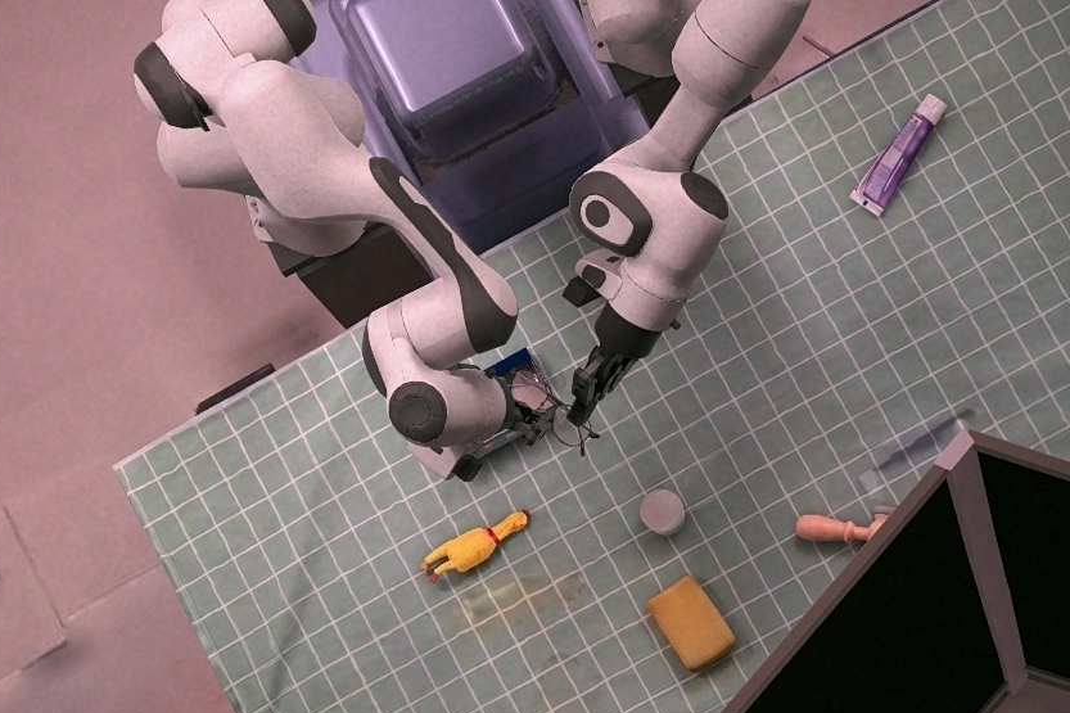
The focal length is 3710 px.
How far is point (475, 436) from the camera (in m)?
4.280
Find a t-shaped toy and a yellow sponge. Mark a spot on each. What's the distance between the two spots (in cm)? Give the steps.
T-shaped toy: pixel (815, 524), depth ≈ 463.4 cm
Yellow sponge: pixel (691, 627), depth ≈ 463.8 cm
Difference in the image plane ≈ 20.0 cm
Depth difference = 463.8 - 463.4 = 0.4 cm
Straight-line distance = √(difference in the image plane² + depth difference²) = √(20.0² + 0.4²) = 20.0 cm
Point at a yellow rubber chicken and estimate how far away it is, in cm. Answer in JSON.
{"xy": [472, 553], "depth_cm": 471.6}
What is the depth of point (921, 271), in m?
4.702
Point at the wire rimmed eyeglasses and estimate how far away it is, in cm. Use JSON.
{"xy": [526, 380], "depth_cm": 449.6}
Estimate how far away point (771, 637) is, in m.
4.652
